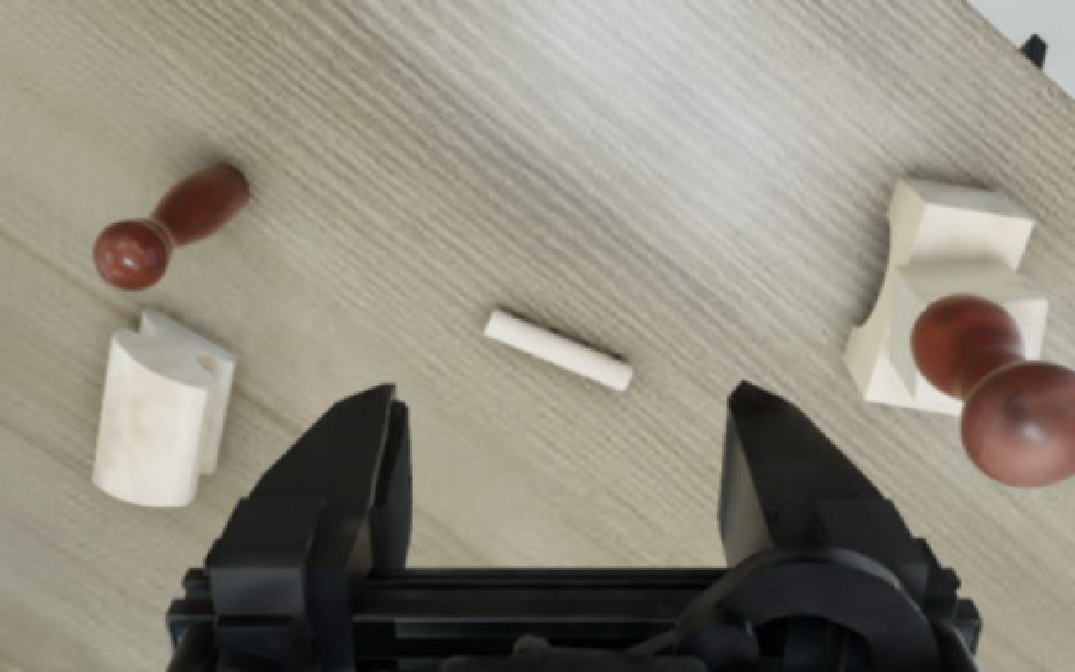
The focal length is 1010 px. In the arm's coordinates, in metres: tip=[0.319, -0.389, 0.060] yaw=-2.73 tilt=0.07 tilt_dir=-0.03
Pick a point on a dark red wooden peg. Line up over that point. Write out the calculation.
Dark red wooden peg: pixel (1010, 427)
Where the gripper would land: (583, 202)
Gap right in the picture ≈ 0.087 m
Gap up in the picture ≈ -0.013 m
Picture right, in the arm's axes = (cos(yaw), sin(yaw)) = (cos(-2.73), sin(-2.73)) = (-0.916, -0.400)
Picture up, in the arm's axes = (-sin(yaw), cos(yaw)) = (0.400, -0.916)
Move = gap right × picture right + gap up × picture up = 0.087 × (-0.916, -0.400) + (-0.013) × (0.400, -0.916) = (-0.085, -0.023) m
New position = tip + move = (0.319, -0.389) + (-0.085, -0.023) = (0.234, -0.412) m
Length of the move = √((-0.085)² + (-0.023)²) = 0.088 m
Lined up already (within 0.02 m)? 0.088 ≥ 0.02, so no
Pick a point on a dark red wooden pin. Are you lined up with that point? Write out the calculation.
Dark red wooden pin: pixel (212, 185)
Where the gripper would land: (583, 202)
Gap right in the picture ≈ -0.105 m
Gap up in the picture ≈ 0.010 m
Picture right, in the arm's axes = (cos(yaw), sin(yaw)) = (cos(-2.73), sin(-2.73)) = (-0.916, -0.400)
Picture up, in the arm's axes = (-sin(yaw), cos(yaw)) = (0.400, -0.916)
Move = gap right × picture right + gap up × picture up = -0.105 × (-0.916, -0.400) + 0.010 × (0.400, -0.916) = (0.100, 0.033) m
New position = tip + move = (0.319, -0.389) + (0.100, 0.033) = (0.419, -0.356) m
Length of the move = √(0.100² + 0.033²) = 0.105 m
Lined up (within 0.02 m)? 0.105 ≥ 0.02, so no
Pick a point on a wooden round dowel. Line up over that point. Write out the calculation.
Wooden round dowel: pixel (528, 340)
Where the gripper would land: (583, 202)
Gap right in the picture ≈ -0.016 m
Gap up in the picture ≈ -0.042 m
Picture right, in the arm's axes = (cos(yaw), sin(yaw)) = (cos(-2.73), sin(-2.73)) = (-0.916, -0.400)
Picture up, in the arm's axes = (-sin(yaw), cos(yaw)) = (0.400, -0.916)
Move = gap right × picture right + gap up × picture up = -0.016 × (-0.916, -0.400) + (-0.042) × (0.400, -0.916) = (-0.002, 0.045) m
New position = tip + move = (0.319, -0.389) + (-0.002, 0.045) = (0.317, -0.344) m
Length of the move = √((-0.002)² + 0.045²) = 0.045 m
Lined up already (within 0.02 m)? 0.045 ≥ 0.02, so no
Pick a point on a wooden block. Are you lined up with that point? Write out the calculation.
Wooden block: pixel (168, 441)
Where the gripper would land: (583, 202)
Gap right in the picture ≈ -0.127 m
Gap up in the picture ≈ -0.069 m
Picture right, in the arm's axes = (cos(yaw), sin(yaw)) = (cos(-2.73), sin(-2.73)) = (-0.916, -0.400)
Picture up, in the arm's axes = (-sin(yaw), cos(yaw)) = (0.400, -0.916)
Move = gap right × picture right + gap up × picture up = -0.127 × (-0.916, -0.400) + (-0.069) × (0.400, -0.916) = (0.089, 0.114) m
New position = tip + move = (0.319, -0.389) + (0.089, 0.114) = (0.408, -0.275) m
Length of the move = √(0.089² + 0.114²) = 0.145 m
Lined up (within 0.02 m)? 0.145 ≥ 0.02, so no
